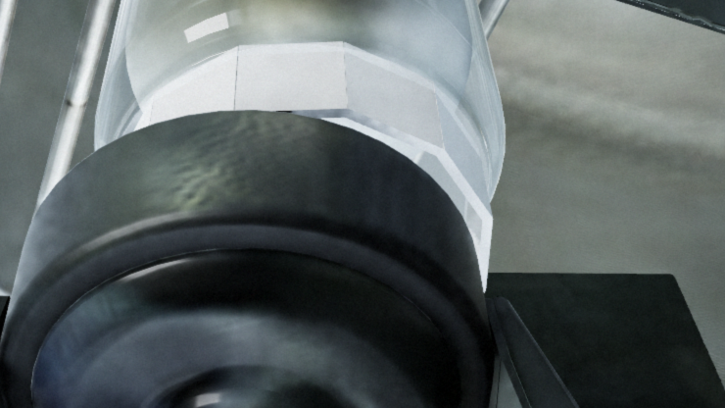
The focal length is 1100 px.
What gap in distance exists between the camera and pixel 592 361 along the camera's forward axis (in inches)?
8.52

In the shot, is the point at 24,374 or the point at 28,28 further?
the point at 28,28

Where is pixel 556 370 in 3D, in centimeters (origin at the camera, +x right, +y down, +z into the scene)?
(3.7, 3.2, 21.3)

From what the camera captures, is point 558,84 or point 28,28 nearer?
point 28,28

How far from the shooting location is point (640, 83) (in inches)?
19.56

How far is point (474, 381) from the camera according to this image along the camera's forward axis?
0.436 ft

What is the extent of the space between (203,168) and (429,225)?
0.027m

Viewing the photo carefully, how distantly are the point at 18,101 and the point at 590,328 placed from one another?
0.218 m

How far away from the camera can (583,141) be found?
49.8 centimetres

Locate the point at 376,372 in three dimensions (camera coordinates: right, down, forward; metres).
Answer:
(0.002, 0.019, 0.124)

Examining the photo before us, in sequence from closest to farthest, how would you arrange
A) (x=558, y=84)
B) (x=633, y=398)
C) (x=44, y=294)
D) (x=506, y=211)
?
1. (x=44, y=294)
2. (x=633, y=398)
3. (x=506, y=211)
4. (x=558, y=84)

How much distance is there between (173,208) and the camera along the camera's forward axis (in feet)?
0.379

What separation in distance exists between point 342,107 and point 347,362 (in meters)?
0.033

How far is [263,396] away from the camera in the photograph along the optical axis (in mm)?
121

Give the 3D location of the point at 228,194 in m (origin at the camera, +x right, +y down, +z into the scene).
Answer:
(-0.014, -0.001, 0.116)

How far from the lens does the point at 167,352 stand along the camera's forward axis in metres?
0.120

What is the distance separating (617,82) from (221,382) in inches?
15.84

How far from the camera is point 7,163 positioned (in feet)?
1.125

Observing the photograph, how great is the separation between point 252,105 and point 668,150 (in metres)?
0.400

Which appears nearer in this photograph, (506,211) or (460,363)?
(460,363)

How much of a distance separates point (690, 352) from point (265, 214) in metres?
0.133

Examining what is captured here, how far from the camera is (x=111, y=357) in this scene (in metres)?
0.121

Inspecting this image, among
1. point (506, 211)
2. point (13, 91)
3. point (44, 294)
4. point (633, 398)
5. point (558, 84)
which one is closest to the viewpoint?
point (44, 294)
